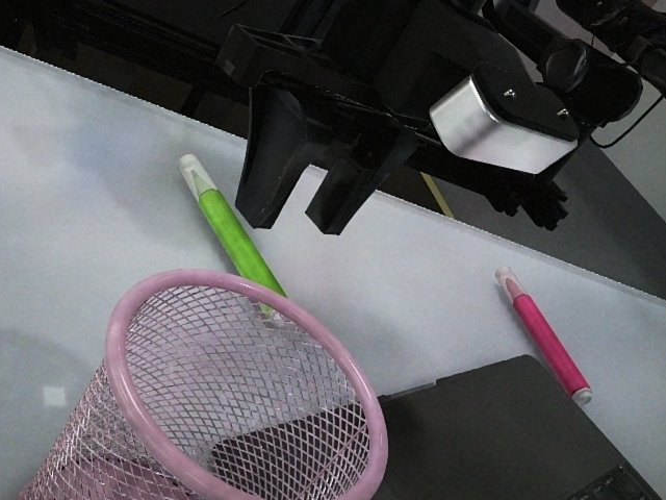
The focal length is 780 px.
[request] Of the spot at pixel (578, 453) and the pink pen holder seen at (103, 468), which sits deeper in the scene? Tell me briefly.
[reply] Probably the spot at pixel (578, 453).
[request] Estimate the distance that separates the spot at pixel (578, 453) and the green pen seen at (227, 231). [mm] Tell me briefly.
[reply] Somewhere around 244 mm.
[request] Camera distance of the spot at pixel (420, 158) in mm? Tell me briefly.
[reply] 929 mm or so.
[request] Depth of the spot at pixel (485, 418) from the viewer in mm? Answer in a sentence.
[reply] That's 439 mm.
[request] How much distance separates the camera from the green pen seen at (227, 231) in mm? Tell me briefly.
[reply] Somewhere near 434 mm.
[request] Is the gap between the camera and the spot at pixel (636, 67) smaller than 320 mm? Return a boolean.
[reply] False
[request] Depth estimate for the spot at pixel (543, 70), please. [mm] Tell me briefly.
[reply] Depth: 873 mm.
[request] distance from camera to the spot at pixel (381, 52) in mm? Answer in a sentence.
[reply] It's 346 mm away.
